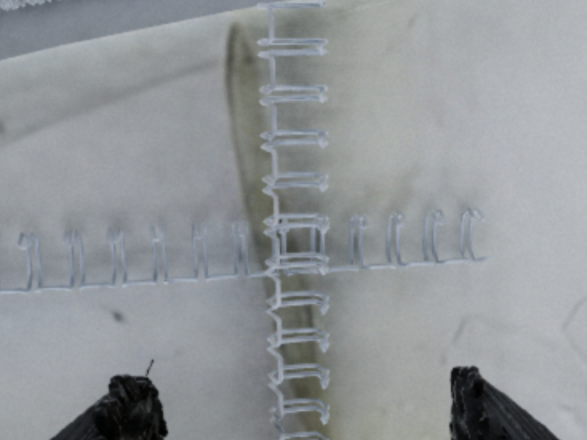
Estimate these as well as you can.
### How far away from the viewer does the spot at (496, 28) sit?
14.0 cm.

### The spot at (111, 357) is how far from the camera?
14.6 cm.

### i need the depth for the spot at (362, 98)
13.8 cm.

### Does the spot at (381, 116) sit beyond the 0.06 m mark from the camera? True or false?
True.

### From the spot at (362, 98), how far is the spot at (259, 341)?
5.9 cm.

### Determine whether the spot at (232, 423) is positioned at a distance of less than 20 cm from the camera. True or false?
True.

